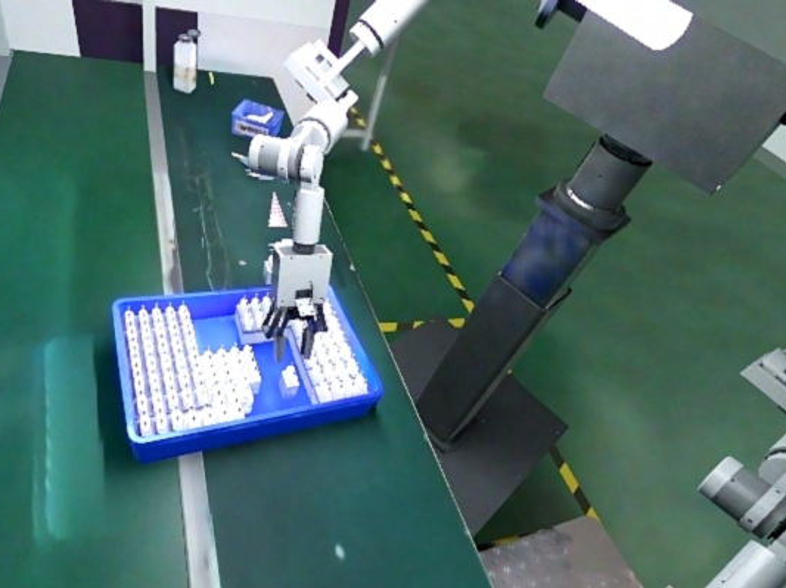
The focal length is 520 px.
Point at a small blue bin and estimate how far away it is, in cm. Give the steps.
Position in the image: (242, 127)
Endpoints: (231, 113), (279, 129)
Size in pixels = sqrt((279 - 231)**2 + (129 - 113)**2) = 51 px
True size ~ 15.9 cm
Distance from the camera = focal length * true size / size in pixels = 520 * 15.9 / 51 = 162.1 cm
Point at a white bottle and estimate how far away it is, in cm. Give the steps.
Position in the image: (182, 62)
Endpoints: (185, 46), (185, 92)
Size in pixels = 92 - 46 = 46 px
True size ~ 15.1 cm
Distance from the camera = focal length * true size / size in pixels = 520 * 15.1 / 46 = 170.7 cm
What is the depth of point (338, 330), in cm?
106.9
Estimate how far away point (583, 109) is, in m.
0.885
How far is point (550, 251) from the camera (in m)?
1.041
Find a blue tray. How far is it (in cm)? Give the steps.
Position in the image: (213, 441)
Endpoints: (132, 456), (368, 408)
Size in pixels = sqrt((368 - 132)**2 + (456 - 408)**2) = 241 px
True size ~ 43.0 cm
Distance from the camera = focal length * true size / size in pixels = 520 * 43.0 / 241 = 92.8 cm
